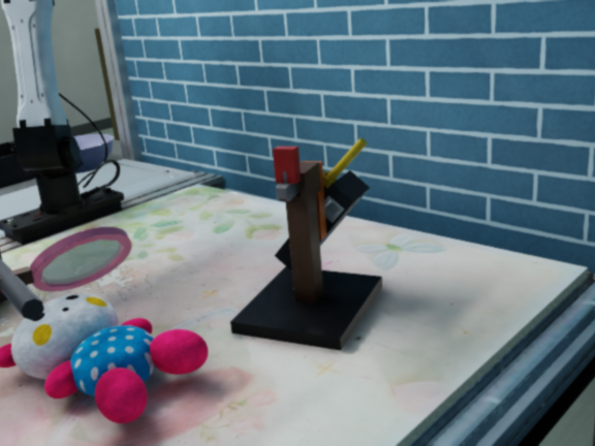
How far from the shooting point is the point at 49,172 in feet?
3.38

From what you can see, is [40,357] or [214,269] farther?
[214,269]

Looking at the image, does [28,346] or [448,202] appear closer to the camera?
[28,346]

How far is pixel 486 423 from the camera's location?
550mm

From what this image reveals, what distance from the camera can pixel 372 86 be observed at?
955mm

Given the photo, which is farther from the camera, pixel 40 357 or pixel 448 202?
pixel 448 202

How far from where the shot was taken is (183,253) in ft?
2.96

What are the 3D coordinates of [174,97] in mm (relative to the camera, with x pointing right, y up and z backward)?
(-243, 247, -1289)

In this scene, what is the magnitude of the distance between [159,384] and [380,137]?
0.52m

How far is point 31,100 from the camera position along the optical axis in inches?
38.55

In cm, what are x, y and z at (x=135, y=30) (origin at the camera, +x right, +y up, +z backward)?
(-32.3, 38.5, -130.7)

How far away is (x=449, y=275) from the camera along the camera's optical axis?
77.2cm

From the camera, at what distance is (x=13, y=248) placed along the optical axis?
1000 millimetres

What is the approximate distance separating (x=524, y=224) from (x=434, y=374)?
0.35m

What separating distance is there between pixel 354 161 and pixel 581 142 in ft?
1.11

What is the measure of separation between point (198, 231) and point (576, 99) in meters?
0.53

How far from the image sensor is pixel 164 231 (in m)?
0.99
